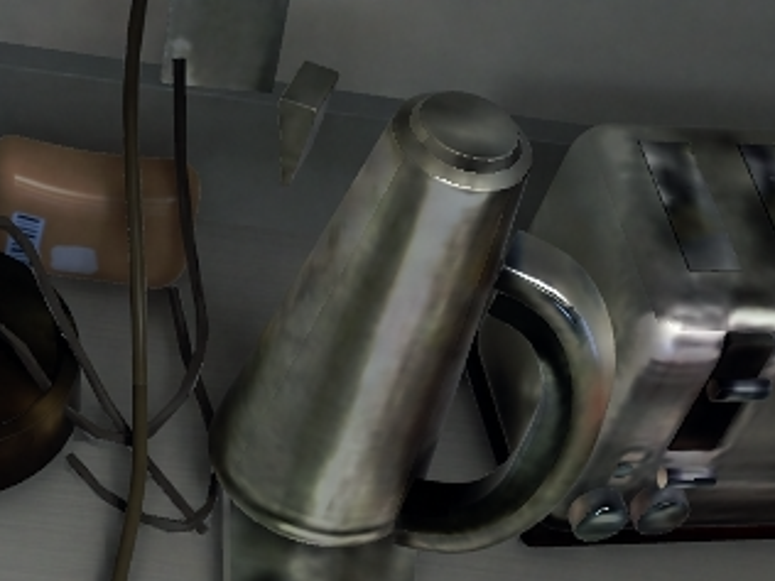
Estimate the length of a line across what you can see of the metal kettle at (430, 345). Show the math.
Actual size: about 15.5 cm
Opposite edges: (301, 268), (595, 444)
Apparent size = sqrt((595 - 301)^2 + (444 - 268)^2) = 343 px
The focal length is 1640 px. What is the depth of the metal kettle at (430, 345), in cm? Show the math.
Distance from the camera = focal length * actual size / apparent size = 1640 * 15.5 / 343 = 74.1 cm
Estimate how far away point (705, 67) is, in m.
0.928
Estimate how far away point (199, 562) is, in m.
0.849
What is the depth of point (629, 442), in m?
0.819
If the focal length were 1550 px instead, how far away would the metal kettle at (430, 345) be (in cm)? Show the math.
Distance from the camera = focal length * actual size / apparent size = 1550 * 15.5 / 343 = 70.0 cm
